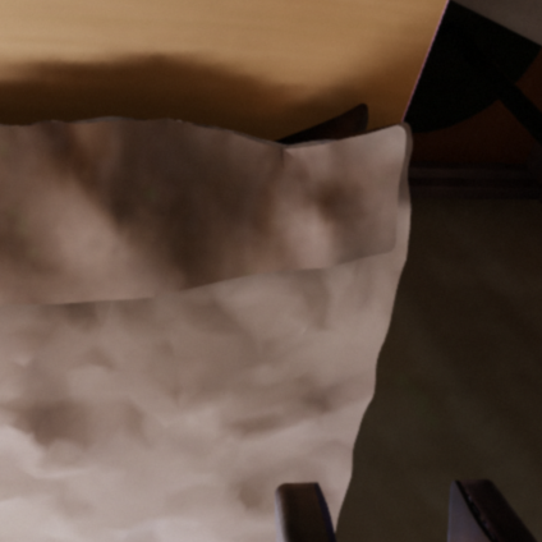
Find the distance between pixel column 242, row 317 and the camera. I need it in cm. 19.6 centimeters
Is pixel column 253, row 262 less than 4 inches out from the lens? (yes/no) no
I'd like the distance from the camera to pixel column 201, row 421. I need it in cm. 20.3 centimeters
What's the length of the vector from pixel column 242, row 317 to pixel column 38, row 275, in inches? 1.8 inches
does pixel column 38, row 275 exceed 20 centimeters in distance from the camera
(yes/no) no
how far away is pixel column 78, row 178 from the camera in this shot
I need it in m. 0.166 meters
